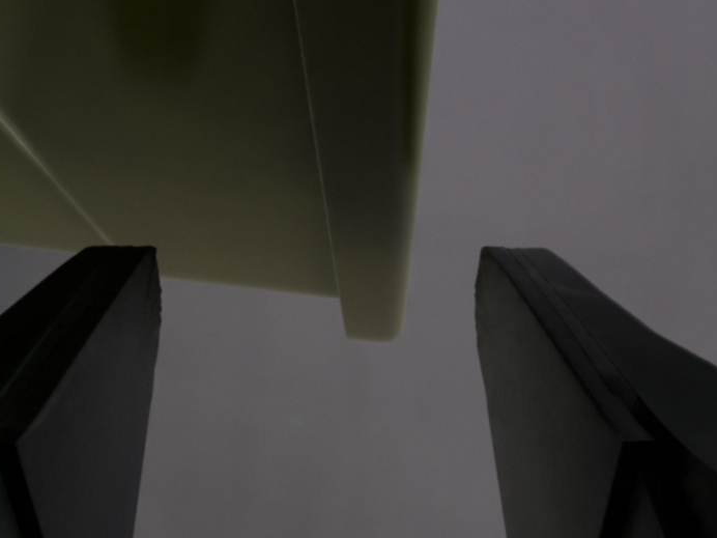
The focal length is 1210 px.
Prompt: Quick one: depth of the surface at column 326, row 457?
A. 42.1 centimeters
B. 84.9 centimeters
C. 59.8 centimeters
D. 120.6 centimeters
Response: A. 42.1 centimeters

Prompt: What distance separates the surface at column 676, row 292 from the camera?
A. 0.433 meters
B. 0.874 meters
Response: A. 0.433 meters

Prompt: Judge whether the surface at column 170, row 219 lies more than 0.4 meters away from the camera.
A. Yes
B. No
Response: B. No

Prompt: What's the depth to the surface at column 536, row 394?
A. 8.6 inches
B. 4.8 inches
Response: B. 4.8 inches

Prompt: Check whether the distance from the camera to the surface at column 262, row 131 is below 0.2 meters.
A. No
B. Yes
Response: B. Yes

